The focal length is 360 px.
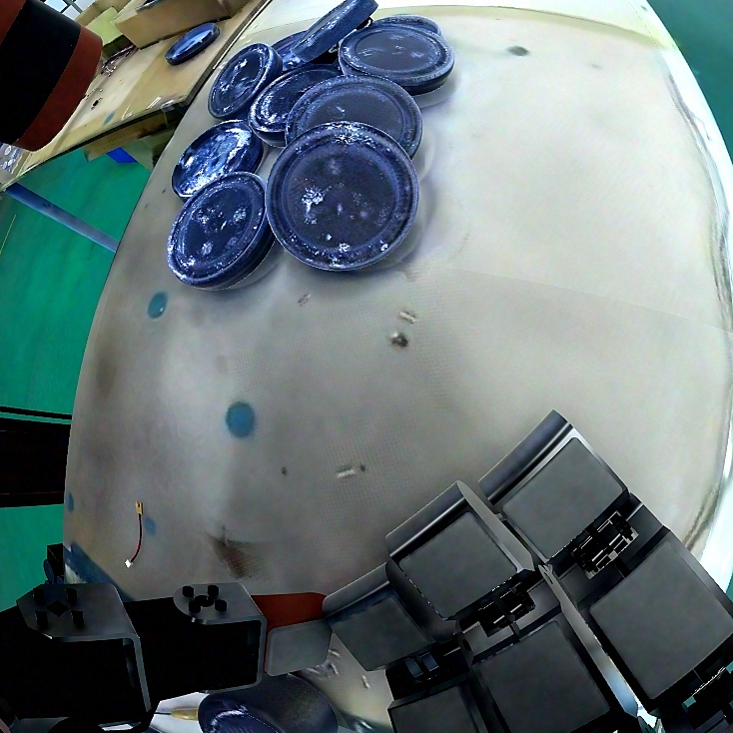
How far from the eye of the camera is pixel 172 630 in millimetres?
73

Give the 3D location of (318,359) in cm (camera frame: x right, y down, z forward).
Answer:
(-2.1, -0.3, 15.4)

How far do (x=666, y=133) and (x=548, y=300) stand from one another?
144mm

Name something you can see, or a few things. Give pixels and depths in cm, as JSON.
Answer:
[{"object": "dark blue round cap", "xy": [205, 31], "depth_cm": 25.1}]

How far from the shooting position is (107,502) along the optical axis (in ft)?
0.581

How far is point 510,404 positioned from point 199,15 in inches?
19.48

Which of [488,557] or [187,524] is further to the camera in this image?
[187,524]

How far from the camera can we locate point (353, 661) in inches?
4.96

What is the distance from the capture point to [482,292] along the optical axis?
0.141 m

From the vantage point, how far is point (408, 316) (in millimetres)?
147

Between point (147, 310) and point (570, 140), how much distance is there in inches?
10.09

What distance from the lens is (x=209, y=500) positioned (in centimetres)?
15.7

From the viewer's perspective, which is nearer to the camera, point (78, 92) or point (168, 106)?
point (78, 92)

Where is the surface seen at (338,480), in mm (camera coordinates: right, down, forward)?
(-12, 47, 143)

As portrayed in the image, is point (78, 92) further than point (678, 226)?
No

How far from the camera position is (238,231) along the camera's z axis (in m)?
0.154

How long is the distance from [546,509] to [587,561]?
1.01 inches

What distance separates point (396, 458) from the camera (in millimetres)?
139
